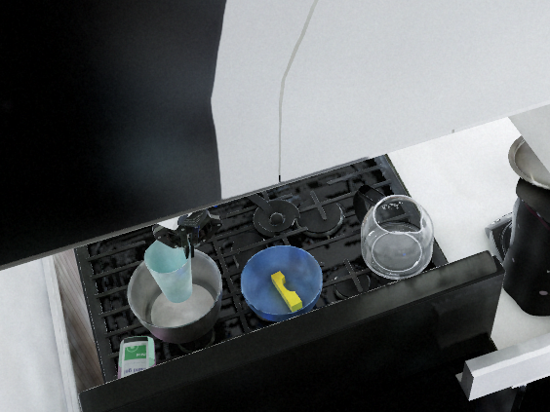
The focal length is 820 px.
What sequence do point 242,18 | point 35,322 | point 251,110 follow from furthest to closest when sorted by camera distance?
point 35,322 → point 251,110 → point 242,18

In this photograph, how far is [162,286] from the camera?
156.7 cm

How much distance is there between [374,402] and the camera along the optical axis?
1660mm

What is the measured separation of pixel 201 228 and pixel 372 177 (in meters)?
0.58

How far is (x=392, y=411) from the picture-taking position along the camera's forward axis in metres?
1.72

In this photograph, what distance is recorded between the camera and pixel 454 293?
142.3 cm

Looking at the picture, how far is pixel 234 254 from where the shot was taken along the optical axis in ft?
5.89

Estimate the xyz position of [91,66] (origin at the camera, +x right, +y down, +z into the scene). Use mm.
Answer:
(-164, -124, 722)

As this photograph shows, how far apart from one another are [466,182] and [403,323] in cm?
56.7

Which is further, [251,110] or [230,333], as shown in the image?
[230,333]

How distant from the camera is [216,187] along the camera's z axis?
0.90 metres

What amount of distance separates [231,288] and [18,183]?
971mm

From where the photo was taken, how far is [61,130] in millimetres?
766

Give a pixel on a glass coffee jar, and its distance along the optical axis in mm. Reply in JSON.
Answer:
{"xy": [384, 251], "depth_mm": 1642}

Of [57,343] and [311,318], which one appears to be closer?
[311,318]

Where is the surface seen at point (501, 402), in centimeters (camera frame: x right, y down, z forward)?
(48.7, 42.3, 176.5)

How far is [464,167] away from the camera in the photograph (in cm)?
192.6

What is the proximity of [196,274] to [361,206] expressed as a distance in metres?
0.38
